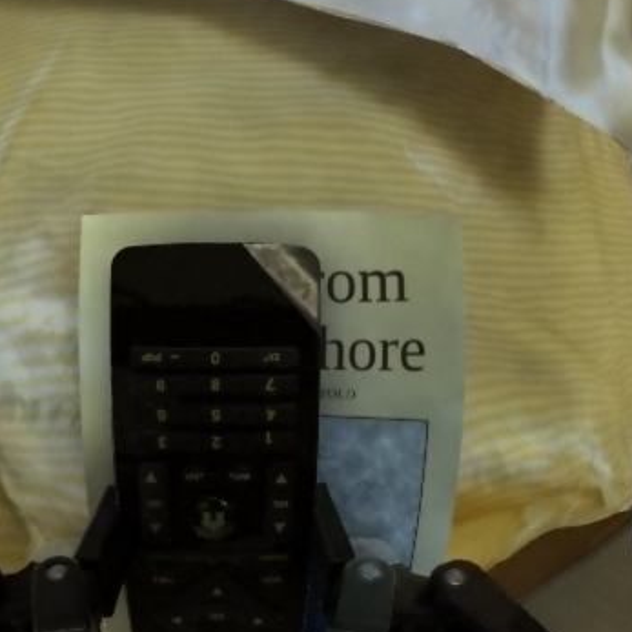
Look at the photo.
the black remote seen at (221, 549) depth: 10.1 cm
the spot at (436, 88) depth: 26.2 cm
the spot at (530, 576) depth: 128.1 cm
